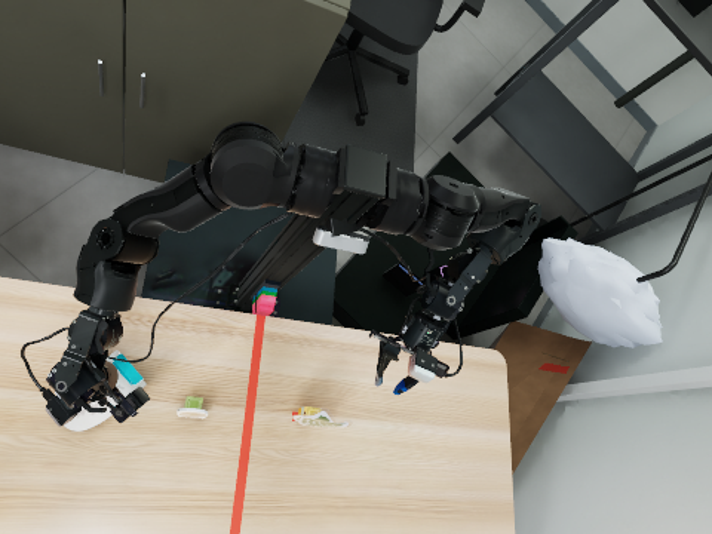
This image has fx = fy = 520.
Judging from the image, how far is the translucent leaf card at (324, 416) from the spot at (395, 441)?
0.31 metres
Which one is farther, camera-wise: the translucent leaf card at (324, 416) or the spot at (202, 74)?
the spot at (202, 74)
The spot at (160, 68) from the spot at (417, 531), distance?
1.26 metres
